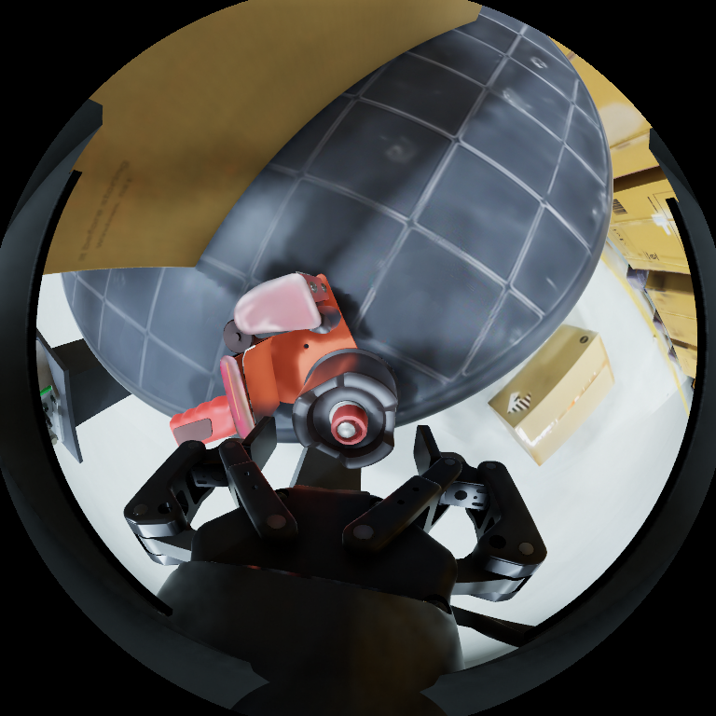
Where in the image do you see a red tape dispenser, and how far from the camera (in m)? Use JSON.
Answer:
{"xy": [328, 392], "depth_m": 0.170}

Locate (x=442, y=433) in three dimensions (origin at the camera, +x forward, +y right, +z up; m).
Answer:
(1.005, 0.351, -0.313)

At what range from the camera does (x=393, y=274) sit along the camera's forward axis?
0.197 m

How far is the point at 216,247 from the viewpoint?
0.638ft

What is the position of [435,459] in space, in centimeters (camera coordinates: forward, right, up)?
(11.0, 3.6, -4.7)

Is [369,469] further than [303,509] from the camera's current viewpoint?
Yes

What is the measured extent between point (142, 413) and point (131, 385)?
1256 mm

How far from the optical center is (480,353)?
21.1 centimetres

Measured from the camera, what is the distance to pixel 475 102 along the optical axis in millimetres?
145

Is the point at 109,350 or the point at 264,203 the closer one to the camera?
the point at 264,203

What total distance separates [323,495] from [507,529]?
0.065 metres

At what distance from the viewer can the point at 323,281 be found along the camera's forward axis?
0.198m

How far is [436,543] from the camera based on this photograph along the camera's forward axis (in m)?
0.062

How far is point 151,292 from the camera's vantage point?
0.206 metres

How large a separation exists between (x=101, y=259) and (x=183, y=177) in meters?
0.073

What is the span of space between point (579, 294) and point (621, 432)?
1784mm

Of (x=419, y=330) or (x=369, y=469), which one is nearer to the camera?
(x=419, y=330)

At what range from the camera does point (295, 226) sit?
18.9cm
